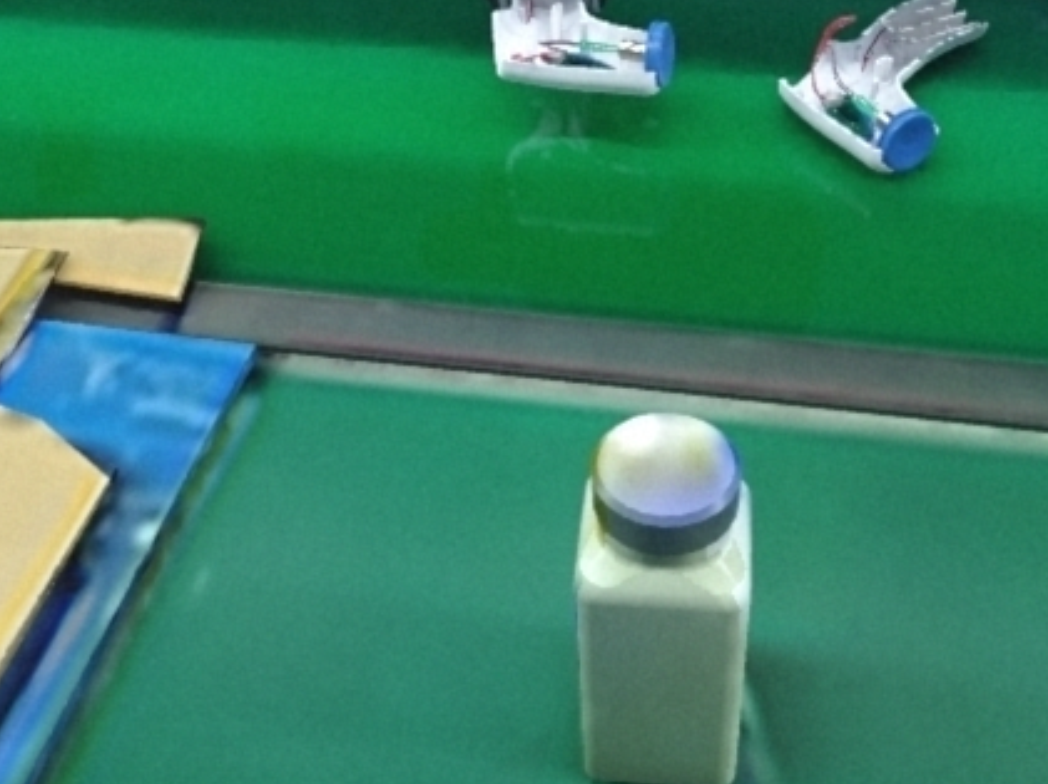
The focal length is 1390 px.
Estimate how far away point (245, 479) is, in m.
0.535
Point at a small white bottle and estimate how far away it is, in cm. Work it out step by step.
Location: (631, 698)
Opposite edges: (575, 629), (746, 635)
Size in pixels = √((746 - 575)² + (635 - 629)²) = 171 px
Actual size ≈ 4.7 cm
Distance from the camera = focal length · actual size / size in pixels = 1390 · 4.7 / 171 = 38.2 cm
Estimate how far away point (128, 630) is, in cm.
48.4
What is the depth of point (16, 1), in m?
0.817
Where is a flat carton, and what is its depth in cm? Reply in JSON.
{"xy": [115, 250], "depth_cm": 61.4}
